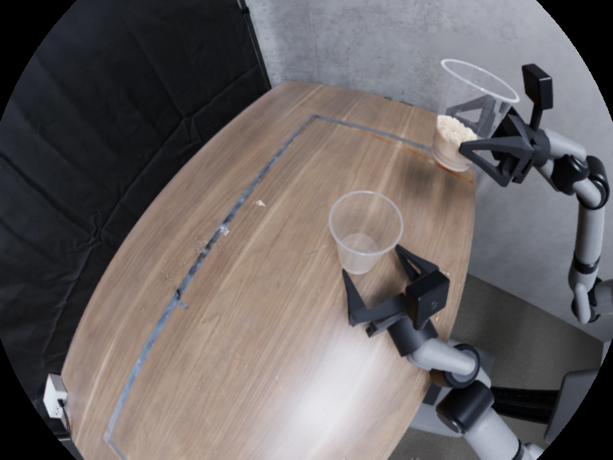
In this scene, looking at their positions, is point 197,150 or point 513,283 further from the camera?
point 513,283

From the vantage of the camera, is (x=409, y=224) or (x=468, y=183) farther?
(x=468, y=183)

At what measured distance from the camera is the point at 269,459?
21.6cm

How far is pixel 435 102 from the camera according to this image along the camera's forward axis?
55.2cm

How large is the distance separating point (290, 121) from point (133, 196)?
481 millimetres

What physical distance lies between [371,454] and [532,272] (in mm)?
1290

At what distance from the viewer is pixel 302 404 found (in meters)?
0.266

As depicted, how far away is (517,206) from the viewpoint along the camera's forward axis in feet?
2.022

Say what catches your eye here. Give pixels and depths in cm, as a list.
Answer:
- clear plastic cup (369,220): 33.3 cm

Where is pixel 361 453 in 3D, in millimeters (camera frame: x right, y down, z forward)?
(83, 340, 212)

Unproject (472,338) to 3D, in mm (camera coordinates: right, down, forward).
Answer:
(973, 632, 947)

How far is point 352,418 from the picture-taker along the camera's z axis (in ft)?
0.810

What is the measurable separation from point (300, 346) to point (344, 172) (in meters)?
0.359

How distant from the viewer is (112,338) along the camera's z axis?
1.077ft

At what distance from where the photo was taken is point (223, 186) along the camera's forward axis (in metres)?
0.495

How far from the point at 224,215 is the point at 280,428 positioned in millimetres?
416

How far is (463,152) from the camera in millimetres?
199

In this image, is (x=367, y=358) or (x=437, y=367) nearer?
(x=437, y=367)
